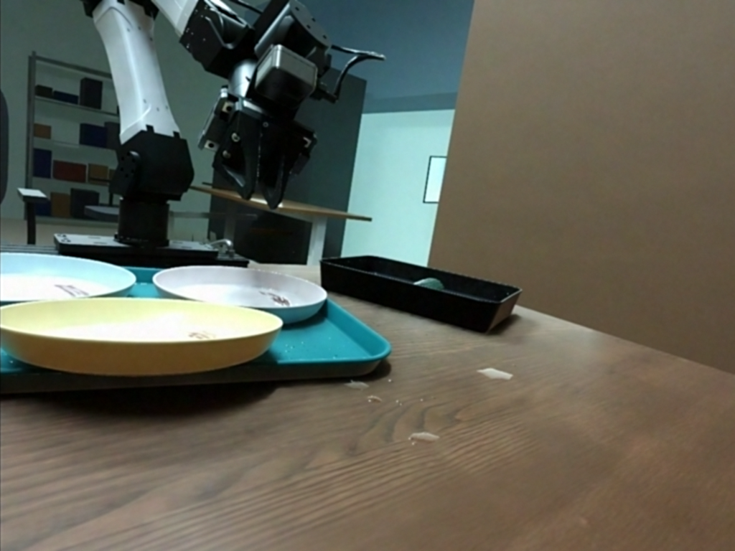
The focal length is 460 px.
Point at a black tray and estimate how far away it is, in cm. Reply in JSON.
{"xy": [453, 303], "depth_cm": 57.0}
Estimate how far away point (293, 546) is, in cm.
18.8
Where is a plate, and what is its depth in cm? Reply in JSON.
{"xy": [128, 338], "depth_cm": 33.1}
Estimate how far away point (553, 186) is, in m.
0.747
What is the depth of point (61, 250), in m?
0.561
